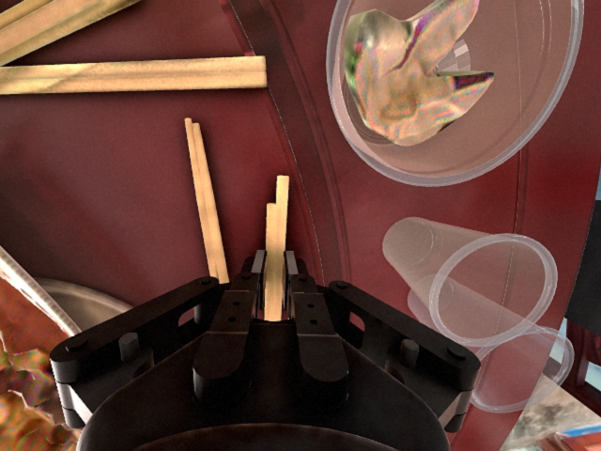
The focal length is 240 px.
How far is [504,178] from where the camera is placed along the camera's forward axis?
0.210 m

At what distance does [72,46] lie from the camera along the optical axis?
0.385ft

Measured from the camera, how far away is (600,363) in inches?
23.88

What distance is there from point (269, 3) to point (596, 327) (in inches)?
17.39

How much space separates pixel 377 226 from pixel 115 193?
0.644ft

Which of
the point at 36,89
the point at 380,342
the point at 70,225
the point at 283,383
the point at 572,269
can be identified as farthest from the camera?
the point at 572,269

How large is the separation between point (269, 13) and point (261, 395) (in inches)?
8.17

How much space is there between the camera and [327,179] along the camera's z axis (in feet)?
0.625

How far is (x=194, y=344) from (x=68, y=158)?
0.146m

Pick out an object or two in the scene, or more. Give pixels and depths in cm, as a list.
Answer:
- chopstick [269,303]: 16.2 cm
- clear cup [487,296]: 16.6 cm
- crumpled beige napkin [381,62]: 12.5 cm

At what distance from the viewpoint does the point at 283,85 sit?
0.168 meters

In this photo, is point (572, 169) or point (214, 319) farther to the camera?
point (572, 169)

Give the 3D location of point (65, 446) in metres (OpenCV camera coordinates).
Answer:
(-0.171, 0.160, 0.157)

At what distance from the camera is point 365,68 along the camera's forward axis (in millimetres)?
125

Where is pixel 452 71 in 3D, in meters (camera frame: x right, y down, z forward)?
(0.097, -0.100, 0.163)

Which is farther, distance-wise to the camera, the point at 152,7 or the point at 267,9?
the point at 267,9

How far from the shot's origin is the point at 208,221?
147 millimetres

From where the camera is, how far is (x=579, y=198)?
0.224m
